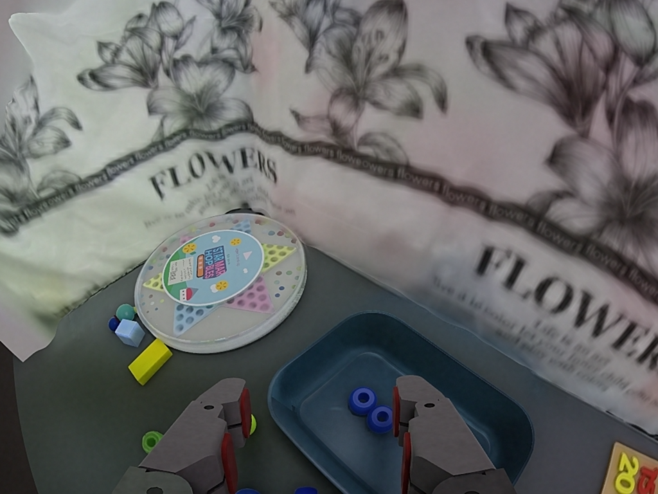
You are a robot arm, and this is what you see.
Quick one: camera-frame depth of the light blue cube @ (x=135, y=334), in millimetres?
About 310 millimetres
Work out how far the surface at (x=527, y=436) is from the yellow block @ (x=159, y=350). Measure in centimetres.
About 41.1 centimetres
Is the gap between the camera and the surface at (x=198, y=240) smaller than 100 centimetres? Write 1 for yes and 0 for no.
1
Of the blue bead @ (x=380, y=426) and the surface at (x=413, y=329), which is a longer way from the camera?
The surface at (x=413, y=329)
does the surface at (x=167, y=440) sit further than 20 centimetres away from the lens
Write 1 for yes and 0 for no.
0
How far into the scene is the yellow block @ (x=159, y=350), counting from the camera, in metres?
About 0.301 metres
